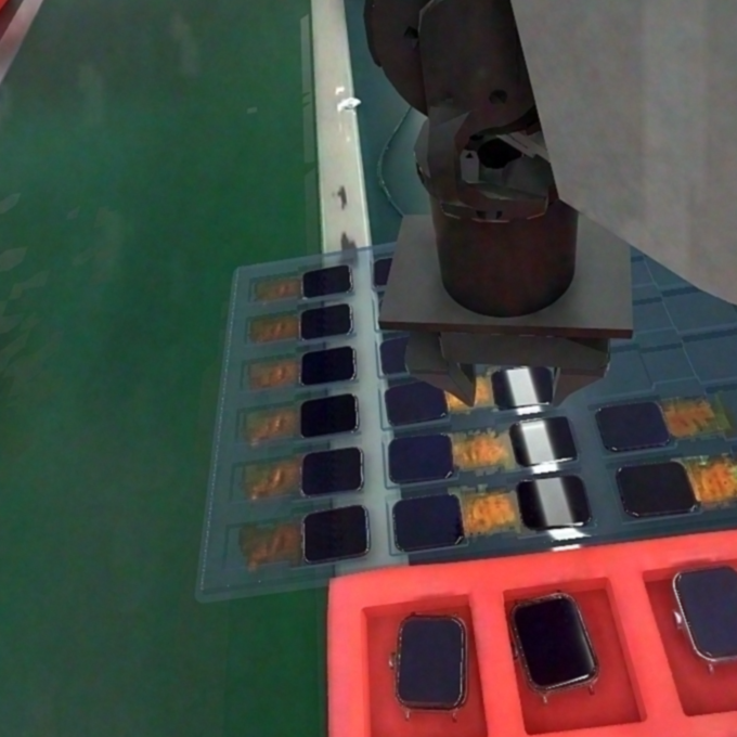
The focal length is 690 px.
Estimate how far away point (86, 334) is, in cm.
55.3
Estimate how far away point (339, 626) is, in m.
0.348
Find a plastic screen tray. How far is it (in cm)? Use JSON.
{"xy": [701, 333], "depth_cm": 45.9}
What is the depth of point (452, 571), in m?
0.358
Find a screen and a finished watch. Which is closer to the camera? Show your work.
Screen: at (646, 487), depth ≈ 39.7 cm
Finished watch: at (435, 654), depth ≈ 33.5 cm
Depths: 33.5 < 39.7
Answer: finished watch
